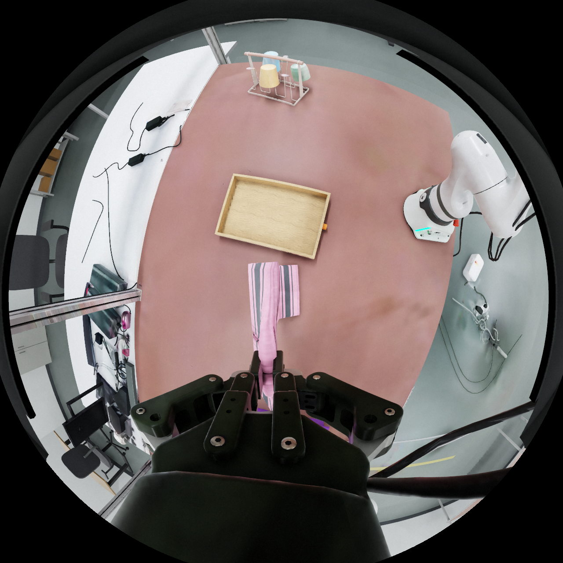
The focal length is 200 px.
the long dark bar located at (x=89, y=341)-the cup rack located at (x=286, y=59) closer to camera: cup rack
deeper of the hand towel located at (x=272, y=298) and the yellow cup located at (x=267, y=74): yellow cup
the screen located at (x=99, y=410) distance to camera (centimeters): 65.6
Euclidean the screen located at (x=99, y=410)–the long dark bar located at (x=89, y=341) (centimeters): 40.7
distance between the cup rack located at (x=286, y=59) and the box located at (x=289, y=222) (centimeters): 60.4
